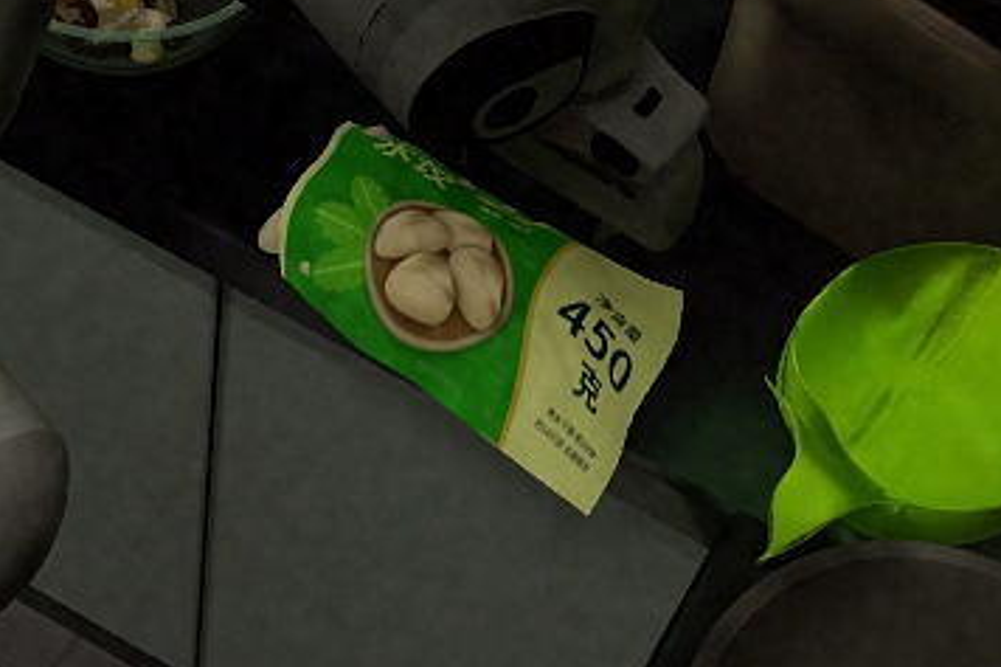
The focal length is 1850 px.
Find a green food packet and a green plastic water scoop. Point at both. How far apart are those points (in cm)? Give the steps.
Green food packet: pixel (524, 339), depth ≈ 109.4 cm
Green plastic water scoop: pixel (991, 386), depth ≈ 117.5 cm
Gap across the image ≈ 29.2 cm
Depth gap = 117.5 - 109.4 = 8.1 cm
Distance = sqrt(gap across the image^2 + depth gap^2) = sqrt(29.2^2 + 8.1^2) = 30.3 cm
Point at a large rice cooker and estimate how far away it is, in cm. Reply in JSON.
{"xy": [870, 94], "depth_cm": 111.0}
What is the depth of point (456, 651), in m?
1.420
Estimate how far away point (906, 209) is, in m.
1.156
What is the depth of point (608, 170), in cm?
107.1
